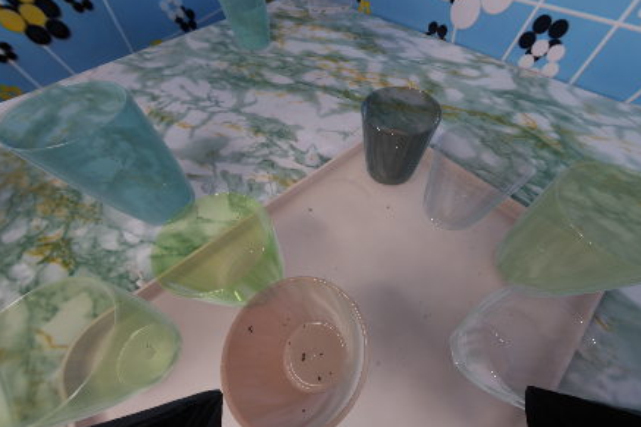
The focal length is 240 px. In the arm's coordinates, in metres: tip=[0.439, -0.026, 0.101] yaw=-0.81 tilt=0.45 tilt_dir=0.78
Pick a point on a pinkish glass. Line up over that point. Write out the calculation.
Pinkish glass: pixel (298, 377)
Where the gripper would land: (360, 387)
Gap right in the picture ≈ -0.045 m
Gap up in the picture ≈ 0.006 m
Picture right, in the arm's axes = (cos(yaw), sin(yaw)) = (cos(-0.81), sin(-0.81)) = (0.689, -0.724)
Picture up, in the arm's axes = (-sin(yaw), cos(yaw)) = (0.724, 0.689)
Move = gap right · picture right + gap up · picture up = -0.045 · (0.689, -0.724) + 0.006 · (0.724, 0.689) = (-0.027, 0.037) m
Target = tip + move = (0.439, -0.026) + (-0.027, 0.037) = (0.412, 0.011) m
Length of the move = √((-0.027)² + 0.037²) = 0.046 m
Already lined up (within 0.02 m)? 0.046 ≥ 0.02, so no
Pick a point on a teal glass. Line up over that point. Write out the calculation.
Teal glass: pixel (99, 151)
Where the gripper would land: (360, 387)
Gap right in the picture ≈ -0.180 m
Gap up in the picture ≈ 0.138 m
Picture right, in the arm's axes = (cos(yaw), sin(yaw)) = (cos(-0.81), sin(-0.81)) = (0.689, -0.724)
Picture up, in the arm's axes = (-sin(yaw), cos(yaw)) = (0.724, 0.689)
Move = gap right · picture right + gap up · picture up = -0.180 · (0.689, -0.724) + 0.138 · (0.724, 0.689) = (-0.024, 0.225) m
Target = tip + move = (0.439, -0.026) + (-0.024, 0.225) = (0.415, 0.199) m
Length of the move = √((-0.024)² + 0.225²) = 0.226 m
Already lined up (within 0.02 m)? 0.226 ≥ 0.02, so no
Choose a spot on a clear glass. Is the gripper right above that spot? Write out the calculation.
Clear glass: pixel (468, 190)
Where the gripper would land: (360, 387)
Gap right in the picture ≈ 0.080 m
Gap up in the picture ≈ 0.125 m
Picture right, in the arm's axes = (cos(yaw), sin(yaw)) = (cos(-0.81), sin(-0.81)) = (0.689, -0.724)
Picture up, in the arm's axes = (-sin(yaw), cos(yaw)) = (0.724, 0.689)
Move = gap right · picture right + gap up · picture up = 0.080 · (0.689, -0.724) + 0.125 · (0.724, 0.689) = (0.146, 0.028) m
Target = tip + move = (0.439, -0.026) + (0.146, 0.028) = (0.585, 0.002) m
Length of the move = √(0.146² + 0.028²) = 0.149 m
Lined up (within 0.02 m)? 0.149 ≥ 0.02, so no
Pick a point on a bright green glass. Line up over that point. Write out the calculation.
Bright green glass: pixel (187, 250)
Where the gripper would land: (360, 387)
Gap right in the picture ≈ -0.127 m
Gap up in the picture ≈ 0.085 m
Picture right, in the arm's axes = (cos(yaw), sin(yaw)) = (cos(-0.81), sin(-0.81)) = (0.689, -0.724)
Picture up, in the arm's axes = (-sin(yaw), cos(yaw)) = (0.724, 0.689)
Move = gap right · picture right + gap up · picture up = -0.127 · (0.689, -0.724) + 0.085 · (0.724, 0.689) = (-0.026, 0.151) m
Target = tip + move = (0.439, -0.026) + (-0.026, 0.151) = (0.413, 0.125) m
Length of the move = √((-0.026)² + 0.151²) = 0.153 m
Already lined up (within 0.02 m)? 0.153 ≥ 0.02, so no
